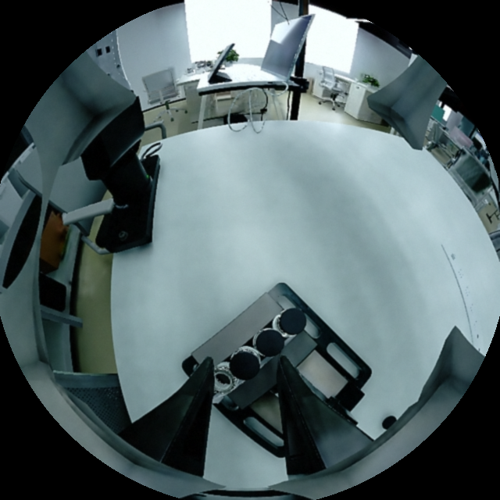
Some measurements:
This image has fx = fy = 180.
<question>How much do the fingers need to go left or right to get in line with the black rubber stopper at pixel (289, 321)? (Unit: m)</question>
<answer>Right by 0.029 m.</answer>
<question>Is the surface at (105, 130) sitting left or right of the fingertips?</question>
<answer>Left.</answer>
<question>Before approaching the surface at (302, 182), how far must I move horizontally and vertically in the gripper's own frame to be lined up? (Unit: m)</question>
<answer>Right by 0.085 m and up by 0.111 m.</answer>
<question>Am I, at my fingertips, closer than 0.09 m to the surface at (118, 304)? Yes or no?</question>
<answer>No.</answer>
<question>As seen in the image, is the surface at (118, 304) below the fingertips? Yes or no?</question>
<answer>No.</answer>
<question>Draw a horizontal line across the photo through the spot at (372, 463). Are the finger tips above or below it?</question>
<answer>Above.</answer>
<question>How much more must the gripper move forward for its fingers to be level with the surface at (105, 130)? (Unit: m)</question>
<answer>0.067 m.</answer>
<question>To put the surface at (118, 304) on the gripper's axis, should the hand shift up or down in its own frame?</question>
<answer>Down.</answer>
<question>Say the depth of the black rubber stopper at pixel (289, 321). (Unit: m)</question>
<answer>0.112 m.</answer>
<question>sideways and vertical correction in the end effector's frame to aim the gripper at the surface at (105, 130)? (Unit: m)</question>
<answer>Left by 0.135 m and up by 0.165 m.</answer>
